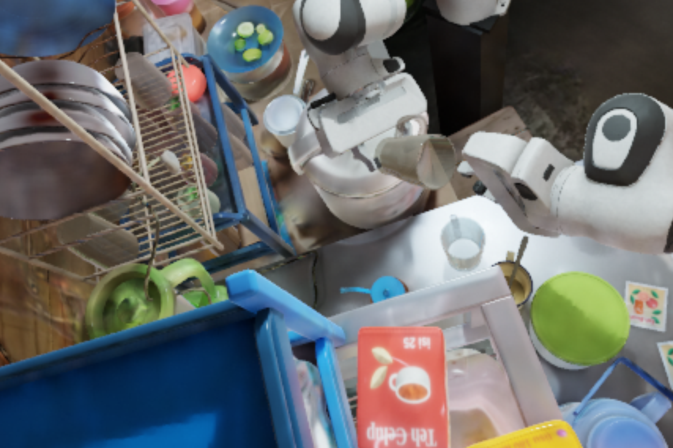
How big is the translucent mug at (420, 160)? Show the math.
Real size ≈ 10.8 cm
Endpoints: (393, 137), (447, 182)
Size in the image = √((447 - 393)² + (182 - 137)²) = 70 px
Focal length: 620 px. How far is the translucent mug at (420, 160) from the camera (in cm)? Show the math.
Depth = focal length × real size / size in the image = 620 × 10.8 / 70 = 95.7 cm
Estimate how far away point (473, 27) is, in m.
1.384
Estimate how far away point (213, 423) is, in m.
0.449
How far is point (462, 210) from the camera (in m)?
1.220
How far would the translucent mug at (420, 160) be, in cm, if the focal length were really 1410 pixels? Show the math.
Depth = focal length × real size / size in the image = 1410 × 10.8 / 70 = 217.5 cm
